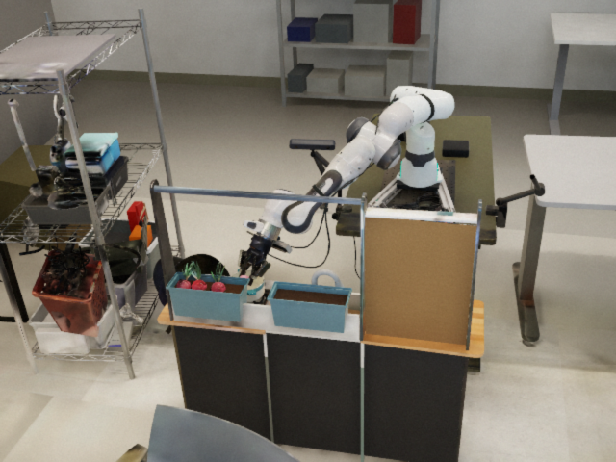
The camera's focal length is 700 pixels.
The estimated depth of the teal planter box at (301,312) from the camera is 2.2 m.
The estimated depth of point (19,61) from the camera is 2.6 m.
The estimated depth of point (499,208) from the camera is 2.7 m.
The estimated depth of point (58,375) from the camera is 3.1 m.
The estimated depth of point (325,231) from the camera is 4.0 m.
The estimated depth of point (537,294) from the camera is 3.4 m.
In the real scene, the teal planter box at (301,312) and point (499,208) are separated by 0.9 m, point to point.
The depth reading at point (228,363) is 2.5 m.
